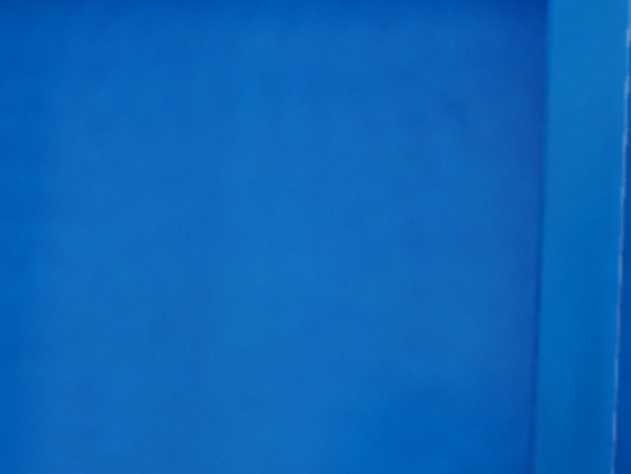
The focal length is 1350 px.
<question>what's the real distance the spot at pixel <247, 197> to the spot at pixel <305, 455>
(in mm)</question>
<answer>32 millimeters</answer>
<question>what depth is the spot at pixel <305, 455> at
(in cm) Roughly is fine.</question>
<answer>16 centimeters</answer>
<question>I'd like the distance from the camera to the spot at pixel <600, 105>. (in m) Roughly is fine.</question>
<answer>0.10 meters</answer>
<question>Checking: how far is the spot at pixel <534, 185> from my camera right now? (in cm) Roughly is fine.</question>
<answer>16 centimeters</answer>
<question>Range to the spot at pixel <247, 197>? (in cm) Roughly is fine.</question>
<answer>17 centimeters</answer>
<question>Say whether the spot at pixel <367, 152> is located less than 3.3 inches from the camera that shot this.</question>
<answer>No</answer>
